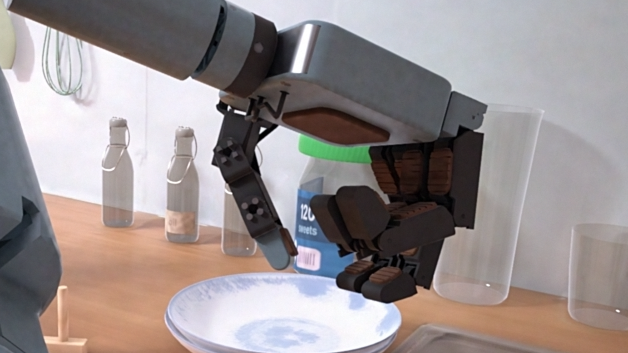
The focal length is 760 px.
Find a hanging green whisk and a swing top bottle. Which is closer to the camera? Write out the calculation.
Hanging green whisk: at (57, 34), depth ~ 114.4 cm
Swing top bottle: at (180, 224), depth ~ 101.3 cm
Compare the depths: 101.3 < 114.4
Answer: swing top bottle
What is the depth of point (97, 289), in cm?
83.0
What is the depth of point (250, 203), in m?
0.455
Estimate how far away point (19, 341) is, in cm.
22.4
